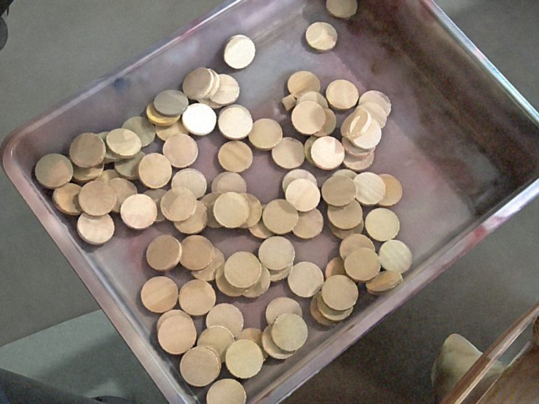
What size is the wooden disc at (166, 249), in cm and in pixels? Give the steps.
Actual size ≈ 3.5 cm
Edges: (153, 268), (175, 238)
Apparent size = √((175 - 153)² + (268 - 238)²) = 37 px
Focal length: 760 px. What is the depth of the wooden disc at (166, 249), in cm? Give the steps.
Depth = focal length · actual size / apparent size = 760 · 3.5 / 37 = 71.9 cm
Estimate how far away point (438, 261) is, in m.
0.68
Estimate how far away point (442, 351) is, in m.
1.02
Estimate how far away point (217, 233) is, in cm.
73.6
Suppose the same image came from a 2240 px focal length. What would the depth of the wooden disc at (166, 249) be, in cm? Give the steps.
Depth = focal length · actual size / apparent size = 2240 · 3.5 / 37 = 211.9 cm
